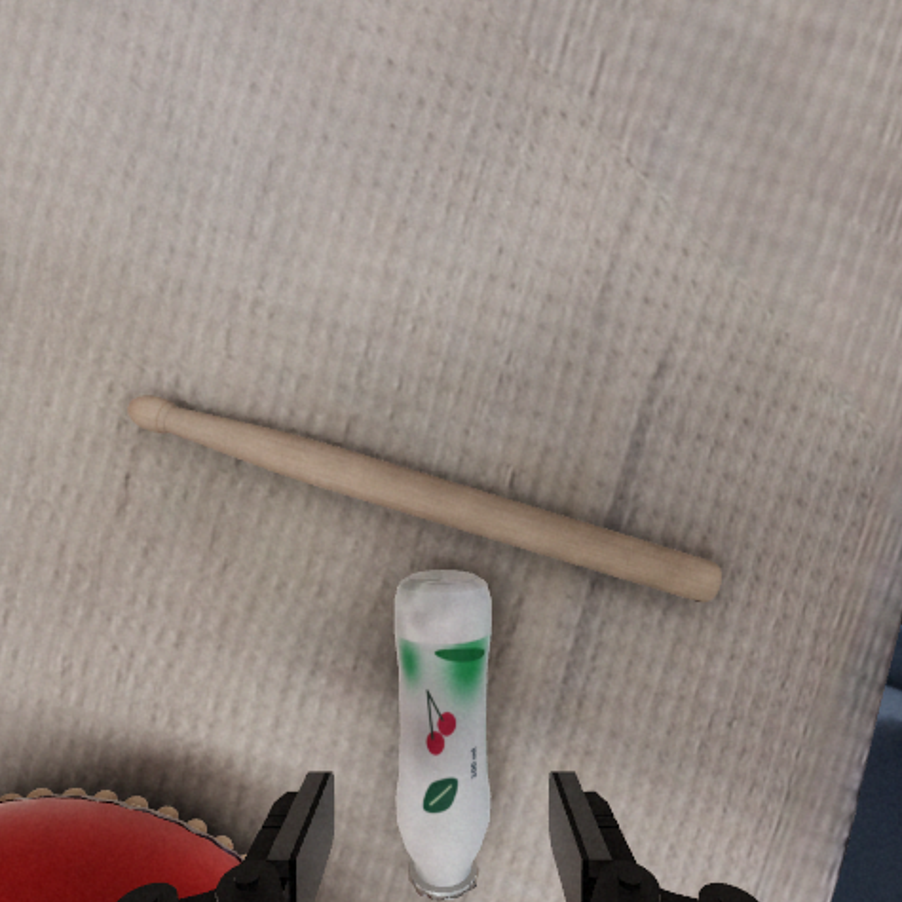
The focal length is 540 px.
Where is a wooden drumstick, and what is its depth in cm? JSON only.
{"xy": [420, 492], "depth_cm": 20.2}
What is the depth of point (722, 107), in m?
0.21
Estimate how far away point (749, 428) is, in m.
0.22
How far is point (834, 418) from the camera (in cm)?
21.5
